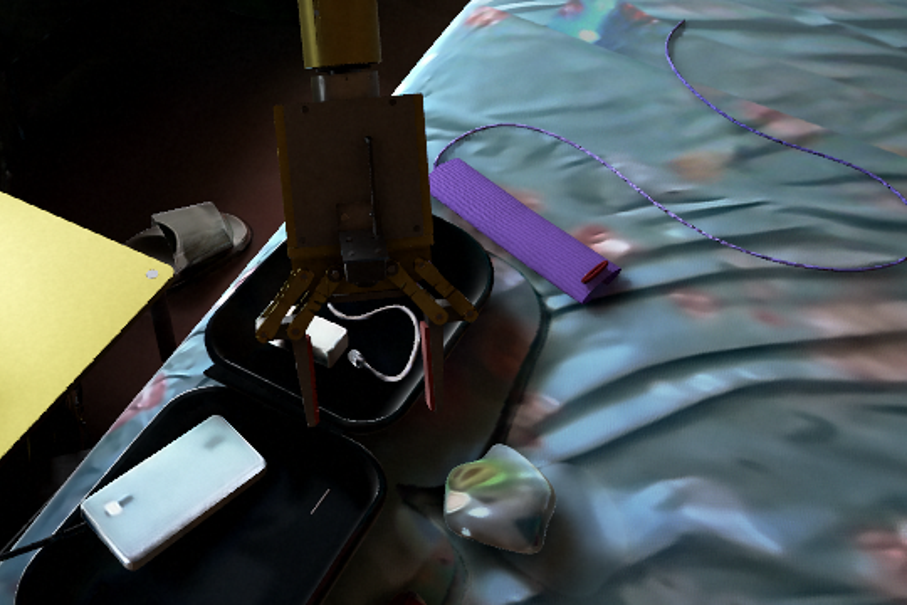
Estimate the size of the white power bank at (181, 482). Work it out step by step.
Real size ≈ 13.2 cm
Edges: (103, 540), (243, 437)
Size in the image = sqrt((243 - 103)^2 + (540 - 437)^2) = 174 px
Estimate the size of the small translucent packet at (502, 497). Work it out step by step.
Real size ≈ 8.2 cm
Edges: (447, 479), (552, 513)
Size in the image = sqrt((552 - 447)^2 + (513 - 479)^2) = 110 px
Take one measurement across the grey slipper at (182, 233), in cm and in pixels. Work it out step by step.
Real size ≈ 9.3 cm
Edges: (171, 210), (200, 268)
Size in the image = sqrt((200 - 171)^2 + (268 - 210)^2) = 65 px
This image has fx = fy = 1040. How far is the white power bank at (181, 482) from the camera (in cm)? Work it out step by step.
Depth = focal length * real size / size in the image = 1040 * 13.2 / 174 = 78.9 cm
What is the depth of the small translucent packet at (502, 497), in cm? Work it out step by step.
Depth = focal length * real size / size in the image = 1040 * 8.2 / 110 = 77.5 cm
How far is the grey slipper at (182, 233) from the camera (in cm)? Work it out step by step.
Depth = focal length * real size / size in the image = 1040 * 9.3 / 65 = 148.8 cm
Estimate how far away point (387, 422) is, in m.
0.78
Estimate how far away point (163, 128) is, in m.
1.68
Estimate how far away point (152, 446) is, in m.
0.80
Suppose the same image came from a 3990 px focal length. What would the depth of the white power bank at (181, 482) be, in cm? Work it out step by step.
Depth = focal length * real size / size in the image = 3990 * 13.2 / 174 = 302.7 cm
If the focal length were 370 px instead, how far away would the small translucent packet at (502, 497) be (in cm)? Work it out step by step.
Depth = focal length * real size / size in the image = 370 * 8.2 / 110 = 27.6 cm
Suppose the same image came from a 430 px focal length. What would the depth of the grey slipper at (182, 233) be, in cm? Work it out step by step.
Depth = focal length * real size / size in the image = 430 * 9.3 / 65 = 61.5 cm
